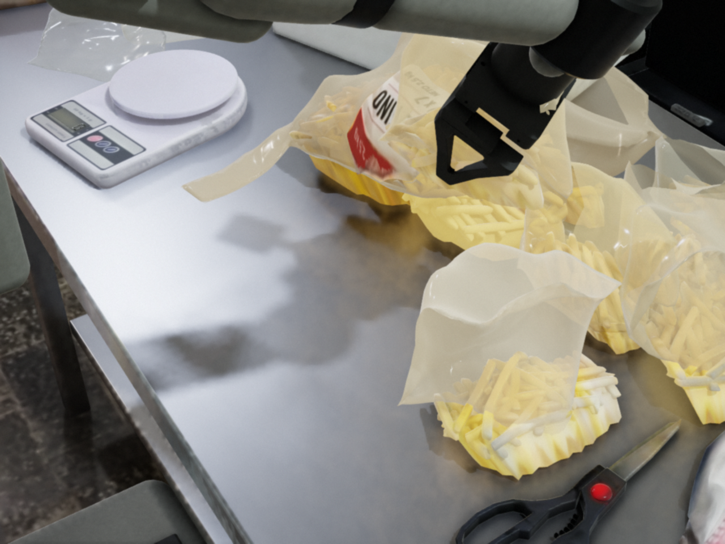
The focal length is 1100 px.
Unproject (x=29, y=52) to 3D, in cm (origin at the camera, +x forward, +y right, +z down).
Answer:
(134.5, -40.5, -26.7)

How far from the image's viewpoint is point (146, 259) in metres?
1.03

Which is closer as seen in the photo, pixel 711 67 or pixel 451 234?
pixel 451 234

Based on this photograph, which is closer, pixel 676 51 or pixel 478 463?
pixel 478 463

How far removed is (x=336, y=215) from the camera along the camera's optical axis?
1.08 m

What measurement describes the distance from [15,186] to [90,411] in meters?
0.99

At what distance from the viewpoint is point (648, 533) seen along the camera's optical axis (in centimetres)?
77.8

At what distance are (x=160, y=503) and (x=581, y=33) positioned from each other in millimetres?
1201

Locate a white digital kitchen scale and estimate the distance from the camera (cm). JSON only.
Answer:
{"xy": [212, 94], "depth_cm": 118.1}

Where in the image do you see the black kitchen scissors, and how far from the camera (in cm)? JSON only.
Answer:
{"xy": [602, 496], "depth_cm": 78.8}

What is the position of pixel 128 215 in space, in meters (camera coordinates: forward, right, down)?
(1.082, -0.230, -0.055)

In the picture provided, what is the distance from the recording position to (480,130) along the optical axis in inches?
30.41

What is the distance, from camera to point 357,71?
1.29 meters

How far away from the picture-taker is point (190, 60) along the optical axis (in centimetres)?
123.9

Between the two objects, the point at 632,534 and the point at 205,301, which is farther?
the point at 205,301

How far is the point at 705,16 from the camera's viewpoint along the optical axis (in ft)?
7.68

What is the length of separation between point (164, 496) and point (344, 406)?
846 mm

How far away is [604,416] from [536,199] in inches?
6.91

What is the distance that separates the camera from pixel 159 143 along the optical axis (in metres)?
1.14
